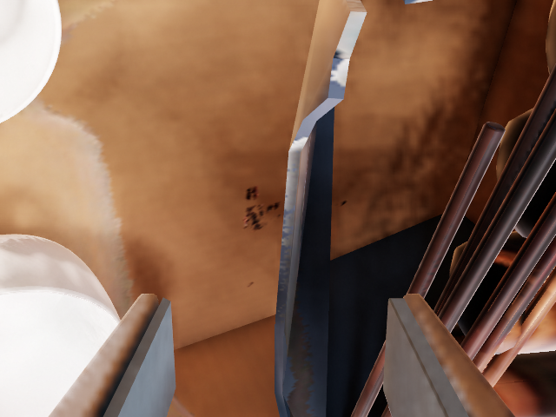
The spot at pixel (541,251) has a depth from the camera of 0.172 m.
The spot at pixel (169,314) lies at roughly 0.104 m from the camera.
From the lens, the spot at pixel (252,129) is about 0.261 m away.
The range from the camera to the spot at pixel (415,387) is 0.084 m.
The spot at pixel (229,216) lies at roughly 0.289 m from the camera.
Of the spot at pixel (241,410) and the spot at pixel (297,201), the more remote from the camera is the spot at pixel (241,410).
